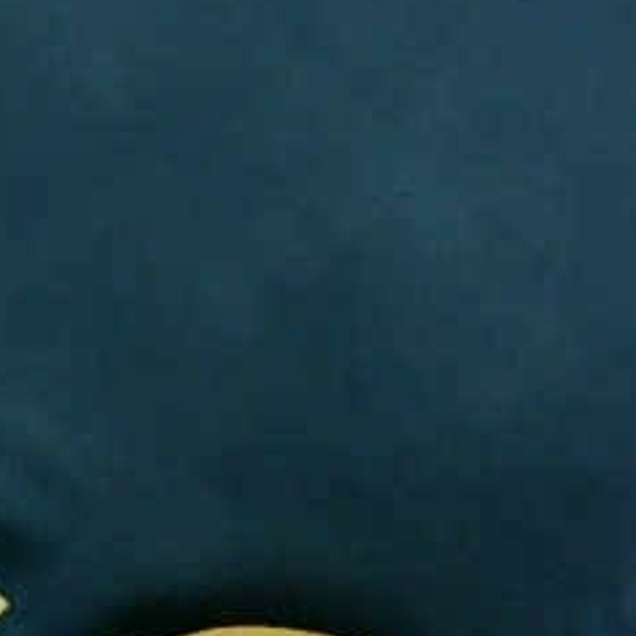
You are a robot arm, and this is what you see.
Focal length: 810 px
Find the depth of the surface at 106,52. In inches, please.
around 3.9in
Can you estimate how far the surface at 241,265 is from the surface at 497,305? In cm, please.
around 3.6cm
